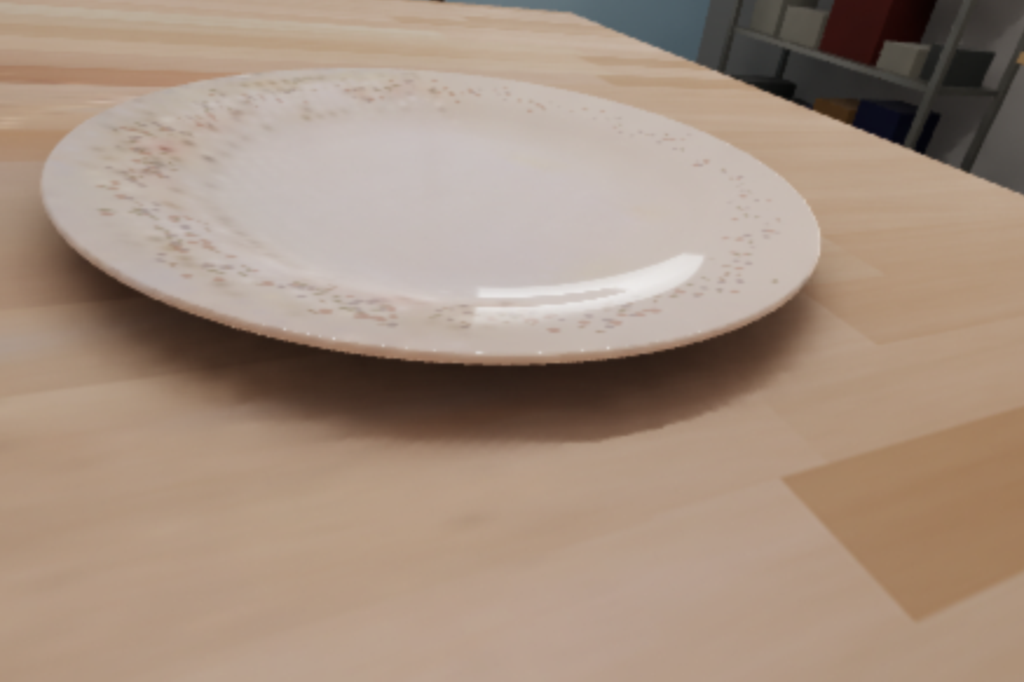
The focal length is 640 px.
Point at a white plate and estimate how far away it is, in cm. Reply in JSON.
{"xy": [537, 188], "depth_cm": 25.6}
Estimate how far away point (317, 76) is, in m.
0.308
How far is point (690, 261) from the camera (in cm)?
20.1
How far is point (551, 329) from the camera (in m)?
0.146
